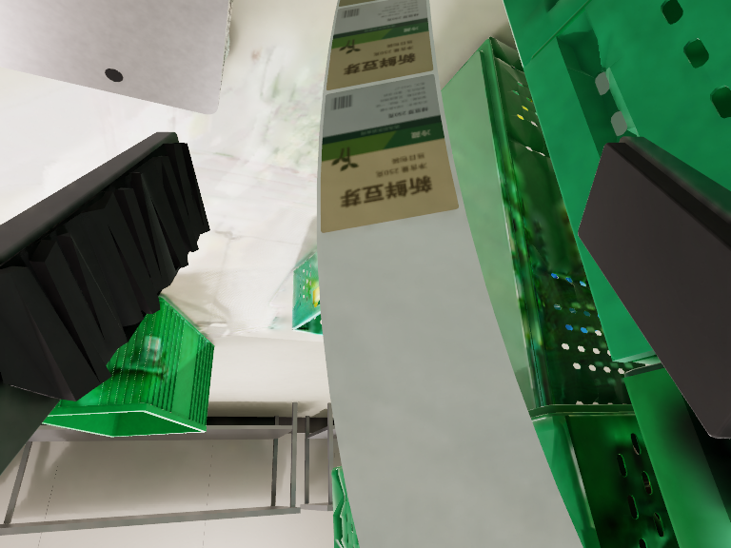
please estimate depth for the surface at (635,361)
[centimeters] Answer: It's 20.3cm away.
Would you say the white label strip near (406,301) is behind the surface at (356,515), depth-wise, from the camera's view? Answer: yes
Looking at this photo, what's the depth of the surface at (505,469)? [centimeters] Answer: The surface at (505,469) sits about 11.9cm away.
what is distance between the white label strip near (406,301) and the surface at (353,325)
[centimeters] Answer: They're about 2.1cm apart.
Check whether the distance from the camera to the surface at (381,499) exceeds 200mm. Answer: no
